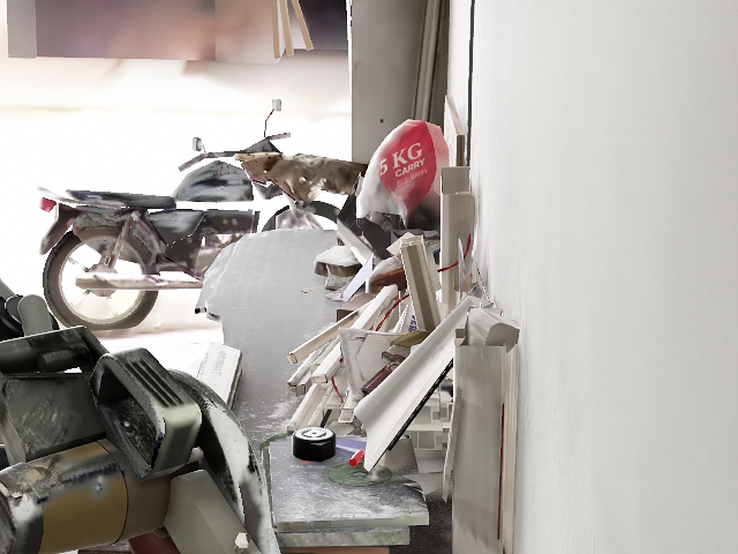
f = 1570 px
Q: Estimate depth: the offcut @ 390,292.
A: 2.89 m
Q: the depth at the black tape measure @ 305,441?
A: 2.05 m
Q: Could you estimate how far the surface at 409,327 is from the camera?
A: 2.55 m
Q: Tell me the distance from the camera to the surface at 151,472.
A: 1.50 m
